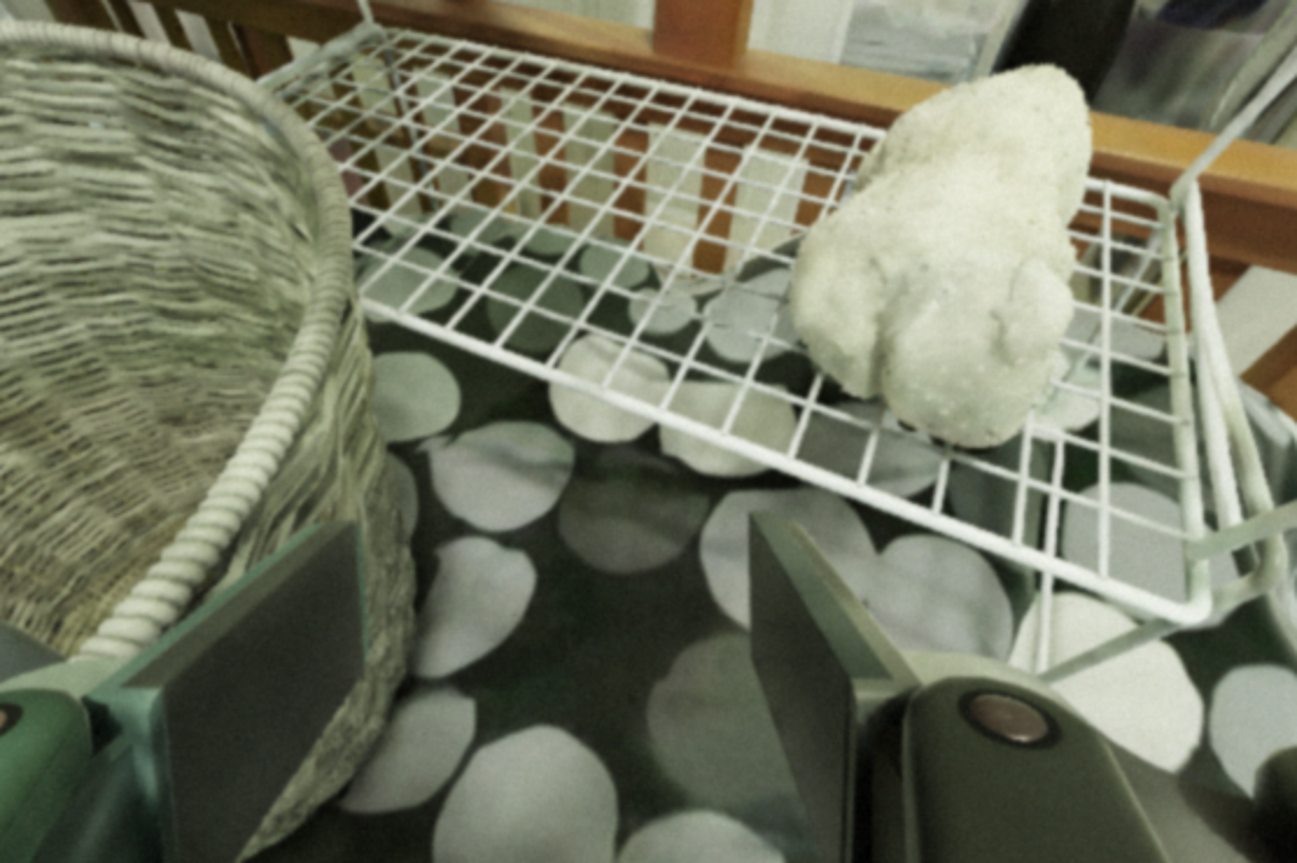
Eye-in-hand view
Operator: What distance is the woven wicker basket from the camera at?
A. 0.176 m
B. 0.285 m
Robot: B
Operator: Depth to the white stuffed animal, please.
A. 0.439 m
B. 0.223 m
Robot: B
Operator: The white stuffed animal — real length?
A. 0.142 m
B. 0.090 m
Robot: A
